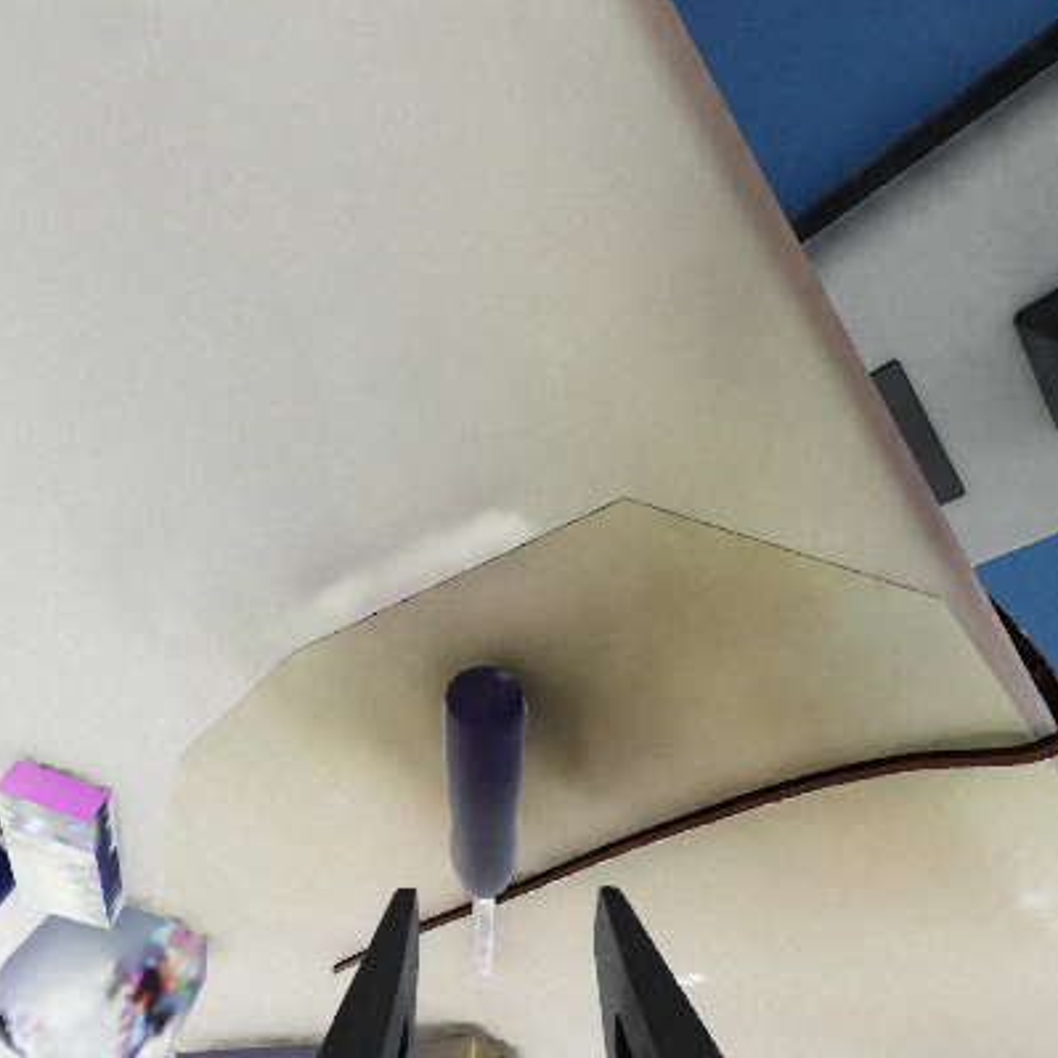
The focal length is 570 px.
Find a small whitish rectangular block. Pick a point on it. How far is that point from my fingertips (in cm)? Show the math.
Where the fingertips would meet: at (507, 908), depth ≈ 9.3 cm
Small whitish rectangular block: at (83, 852), depth ≈ 13.5 cm
Forward = object depth − fingertip depth = 13.5 − 9.3 = 4.2 cm
Right of the fingertips ≈ -9.9 cm
Down from the fingertips ≈ 1.5 cm
Distance = √(forward² + right² + down²) = √(4.2² + (-9.9)² + 1.5²) = 10.9 cm
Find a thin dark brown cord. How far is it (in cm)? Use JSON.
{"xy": [993, 757], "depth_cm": 8.5}
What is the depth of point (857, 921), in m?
0.124
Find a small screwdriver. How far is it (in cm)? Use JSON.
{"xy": [489, 778], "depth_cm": 8.6}
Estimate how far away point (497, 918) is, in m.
0.146
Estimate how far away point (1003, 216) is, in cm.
49.9
